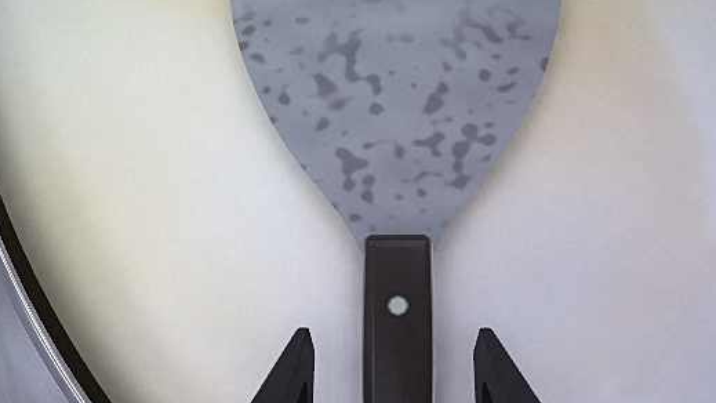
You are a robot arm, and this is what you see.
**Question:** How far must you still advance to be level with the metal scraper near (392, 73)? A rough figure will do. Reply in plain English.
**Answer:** The metal scraper near (392, 73) lies ahead of the gripper tips, along the gripper axis, by 6 centimeters.

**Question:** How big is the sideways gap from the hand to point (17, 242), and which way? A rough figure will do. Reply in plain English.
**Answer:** In the left-right direction, point (17, 242) is displaced from the claw by 17 centimeters to the left.

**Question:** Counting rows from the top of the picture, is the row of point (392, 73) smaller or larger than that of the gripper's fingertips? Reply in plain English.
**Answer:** The row number is smaller for point (392, 73).

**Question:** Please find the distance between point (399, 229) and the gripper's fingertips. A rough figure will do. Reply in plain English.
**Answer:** The gap between the jaw tips and point (399, 229) is about 4 centimeters.

